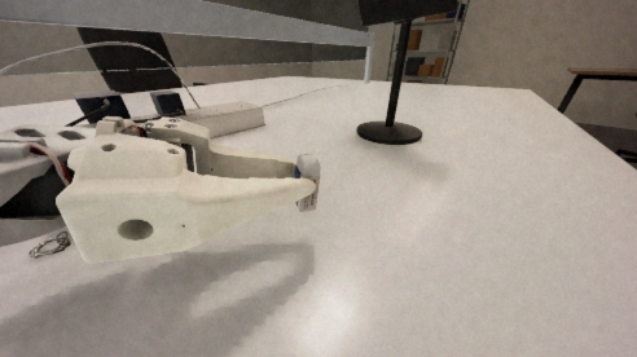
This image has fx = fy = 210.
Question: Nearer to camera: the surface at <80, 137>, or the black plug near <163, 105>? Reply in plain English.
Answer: That would be the surface at <80, 137>.

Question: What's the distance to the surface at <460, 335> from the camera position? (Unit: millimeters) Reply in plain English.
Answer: I'd estimate 103 mm.

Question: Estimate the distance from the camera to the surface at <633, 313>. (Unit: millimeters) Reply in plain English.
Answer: Estimated at 111 mm.

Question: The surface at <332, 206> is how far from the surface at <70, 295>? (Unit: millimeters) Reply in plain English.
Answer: 177 mm or so.

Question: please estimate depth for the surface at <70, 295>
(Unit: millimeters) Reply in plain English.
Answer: I'd say 121 mm.

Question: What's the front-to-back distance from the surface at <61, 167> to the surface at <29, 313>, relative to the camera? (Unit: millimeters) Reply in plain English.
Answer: About 32 mm.

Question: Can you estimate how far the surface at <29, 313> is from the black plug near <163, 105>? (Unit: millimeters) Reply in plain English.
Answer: That's roughly 275 mm.

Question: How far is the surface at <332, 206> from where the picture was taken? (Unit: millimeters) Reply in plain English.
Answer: It's 191 mm away.

